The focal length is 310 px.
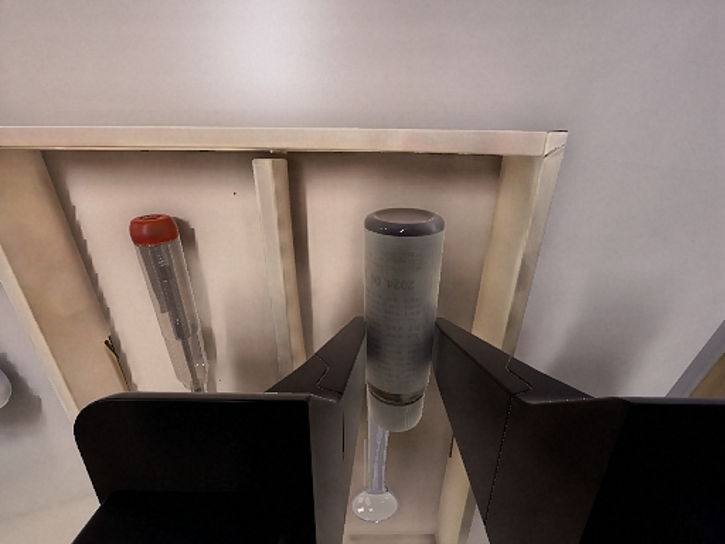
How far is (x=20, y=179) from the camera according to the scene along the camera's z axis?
104mm

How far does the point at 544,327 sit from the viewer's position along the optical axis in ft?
0.478

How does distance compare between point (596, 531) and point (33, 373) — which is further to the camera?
point (33, 373)

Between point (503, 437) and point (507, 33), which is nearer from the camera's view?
point (503, 437)

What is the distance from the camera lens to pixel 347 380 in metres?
0.065

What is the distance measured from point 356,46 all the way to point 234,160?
57 mm

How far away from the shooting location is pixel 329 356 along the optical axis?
0.247 ft

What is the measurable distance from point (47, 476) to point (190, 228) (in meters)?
0.194

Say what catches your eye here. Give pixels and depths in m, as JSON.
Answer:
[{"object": "clear plastic spoon", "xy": [384, 509], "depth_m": 0.193}, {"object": "small bottle", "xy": [401, 369], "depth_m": 0.099}]

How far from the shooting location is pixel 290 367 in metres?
0.121

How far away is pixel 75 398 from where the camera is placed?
0.126 metres

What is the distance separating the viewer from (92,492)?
0.628 ft

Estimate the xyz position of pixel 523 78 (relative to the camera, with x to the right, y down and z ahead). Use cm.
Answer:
(5.4, -6.5, 10.5)

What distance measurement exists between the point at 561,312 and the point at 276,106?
5.77 inches

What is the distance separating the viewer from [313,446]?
0.040 meters

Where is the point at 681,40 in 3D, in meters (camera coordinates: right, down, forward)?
(0.104, -0.075, 0.101)

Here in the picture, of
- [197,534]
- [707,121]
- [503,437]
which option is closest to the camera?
[197,534]
